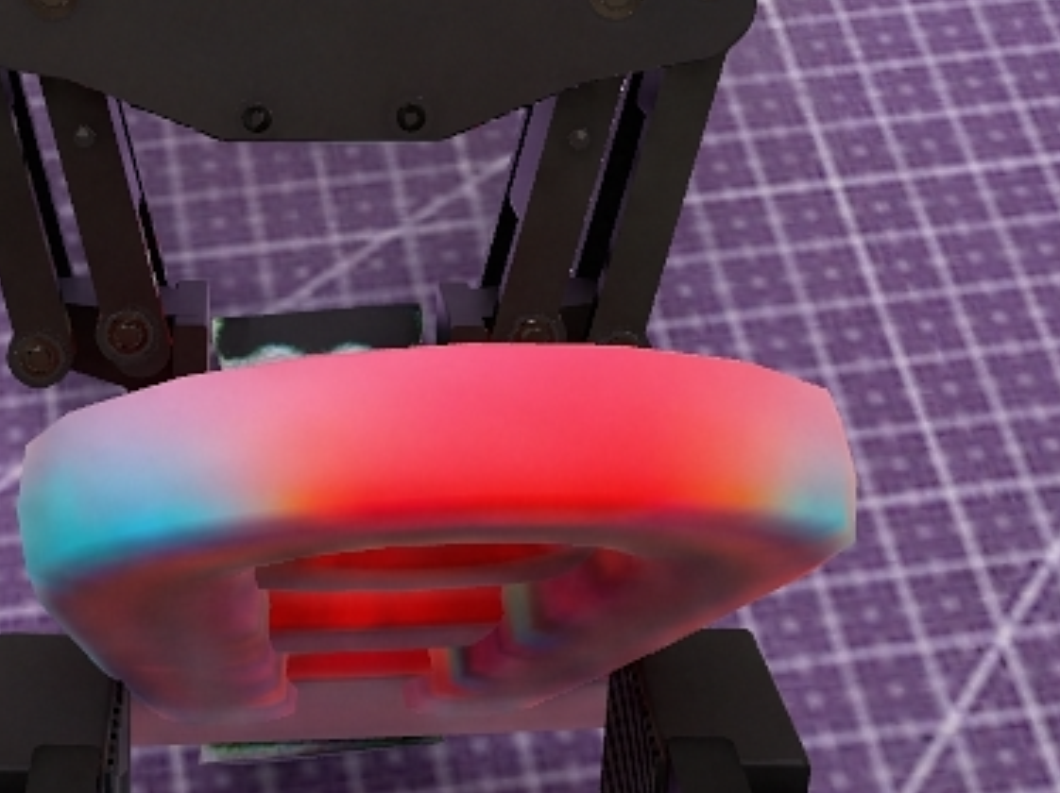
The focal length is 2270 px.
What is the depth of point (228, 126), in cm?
24.3
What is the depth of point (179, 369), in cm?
25.4
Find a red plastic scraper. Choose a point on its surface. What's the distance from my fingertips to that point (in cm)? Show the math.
Where the fingertips would meet: pixel (366, 725), depth ≈ 15.1 cm
Red plastic scraper: pixel (503, 505), depth ≈ 8.5 cm
Ahead = object depth − fingertip depth = 8.5 − 15.1 = -6.6 cm
Right of the fingertips ≈ 0.2 cm
Down from the fingertips ≈ -2.2 cm
Total distance = √(ahead² + right² + down²) = √((-6.6)² + 0.2² + (-2.2)²) = 7.0 cm
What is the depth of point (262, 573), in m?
0.110
